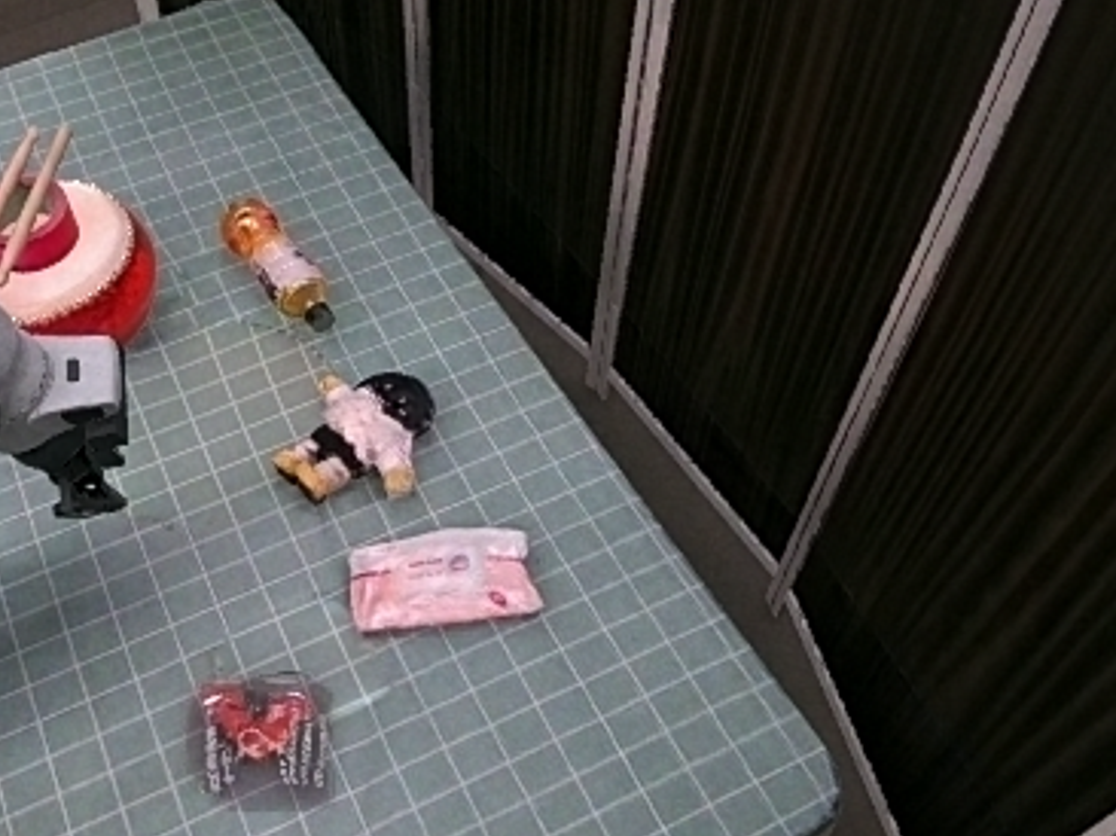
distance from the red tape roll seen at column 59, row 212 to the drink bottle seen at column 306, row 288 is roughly 0.28 m
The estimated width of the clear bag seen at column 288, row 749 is 0.14 m.
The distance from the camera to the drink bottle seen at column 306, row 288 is 1.39 m.
